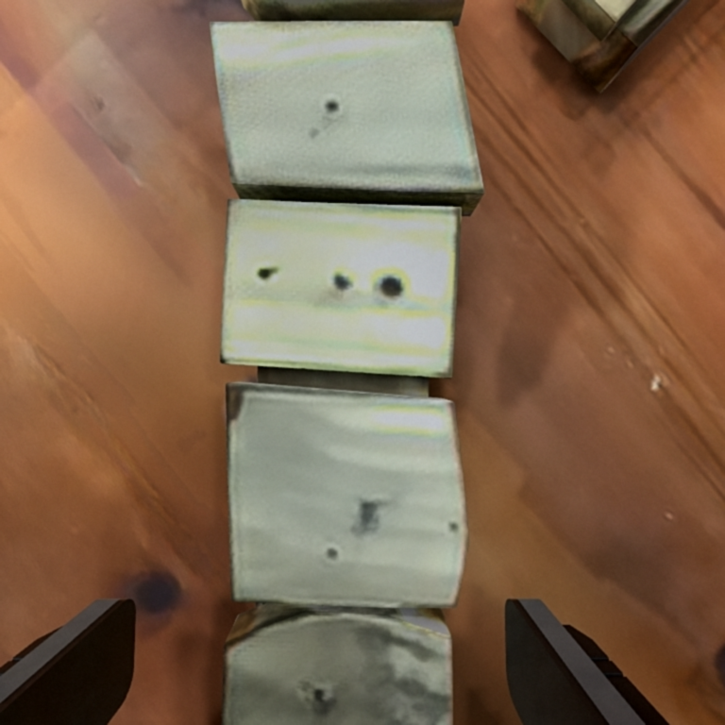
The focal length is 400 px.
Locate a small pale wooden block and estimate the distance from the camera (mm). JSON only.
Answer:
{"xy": [284, 258], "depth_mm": 110}

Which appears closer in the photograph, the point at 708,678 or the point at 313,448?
the point at 313,448

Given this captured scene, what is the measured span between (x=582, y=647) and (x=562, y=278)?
12.8 cm

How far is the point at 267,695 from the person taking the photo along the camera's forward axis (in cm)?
10.5

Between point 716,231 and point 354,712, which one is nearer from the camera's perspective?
point 354,712

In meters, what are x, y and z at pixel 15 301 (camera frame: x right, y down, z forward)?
(-0.141, -0.025, 0.162)

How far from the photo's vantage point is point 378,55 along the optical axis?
0.109 meters

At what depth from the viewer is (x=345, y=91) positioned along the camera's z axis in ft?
0.358

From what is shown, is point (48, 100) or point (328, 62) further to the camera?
point (48, 100)

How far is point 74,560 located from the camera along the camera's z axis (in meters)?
0.159

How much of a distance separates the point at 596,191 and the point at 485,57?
0.071 m

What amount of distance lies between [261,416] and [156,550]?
3.83 inches

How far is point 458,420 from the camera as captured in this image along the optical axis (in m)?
0.160

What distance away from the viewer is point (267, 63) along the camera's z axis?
10.9 centimetres

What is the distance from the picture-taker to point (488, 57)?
163mm

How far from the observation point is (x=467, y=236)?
16.2cm

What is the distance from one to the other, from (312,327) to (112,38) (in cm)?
16.3

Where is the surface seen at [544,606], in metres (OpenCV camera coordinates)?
(0.039, 0.052, 0.085)
